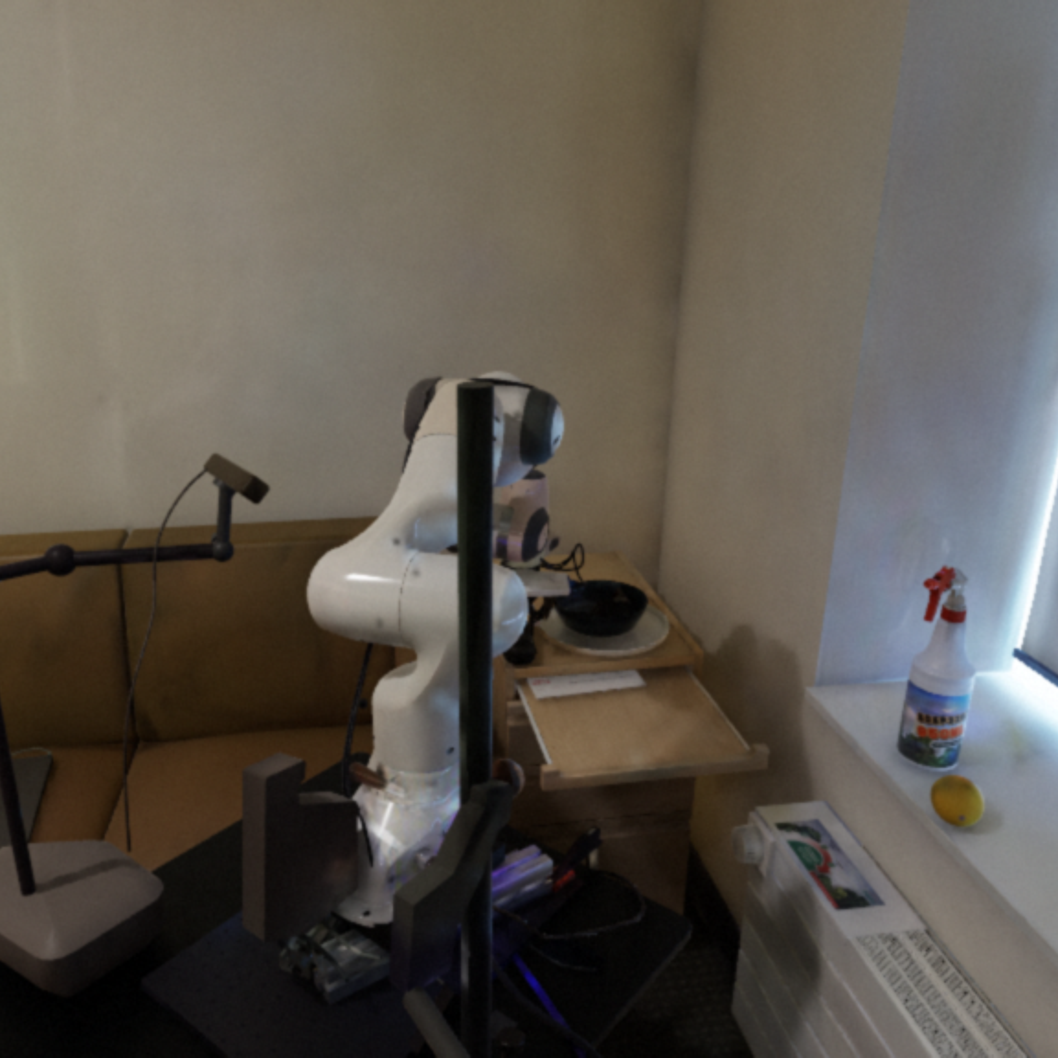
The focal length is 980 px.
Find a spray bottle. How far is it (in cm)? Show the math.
Position in the image: (922, 722)
Edge pixels: (923, 769), (952, 622)
Size in the image = √((952 - 923)² + (769 - 622)²) = 150 px
Physical size ≈ 22.8 cm
Distance from the camera = focal length · physical size / size in the image = 980 · 22.8 / 150 = 149.0 cm
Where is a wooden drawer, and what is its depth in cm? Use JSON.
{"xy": [682, 715], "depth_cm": 175.0}
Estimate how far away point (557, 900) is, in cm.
123.4
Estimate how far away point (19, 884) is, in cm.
113.7
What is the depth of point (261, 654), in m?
2.127
